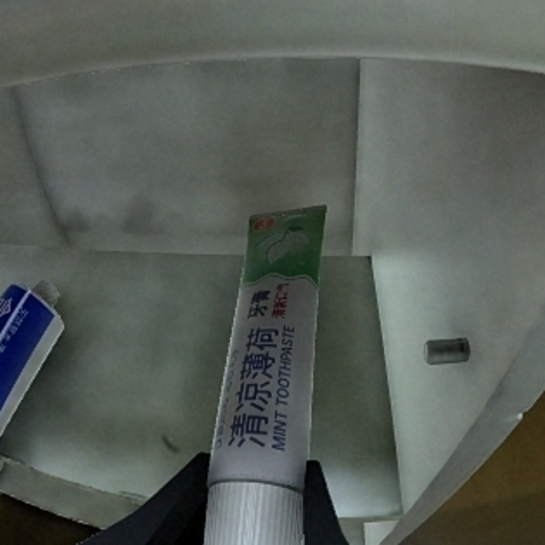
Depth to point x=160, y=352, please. 7.1 inches.
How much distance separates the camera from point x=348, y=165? 12.0 inches.
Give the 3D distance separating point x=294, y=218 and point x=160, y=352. 3.7 inches.
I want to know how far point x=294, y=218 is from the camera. 7.9 inches.
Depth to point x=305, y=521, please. 2.9 inches.
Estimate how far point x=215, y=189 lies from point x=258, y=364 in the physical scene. 9.4 inches.
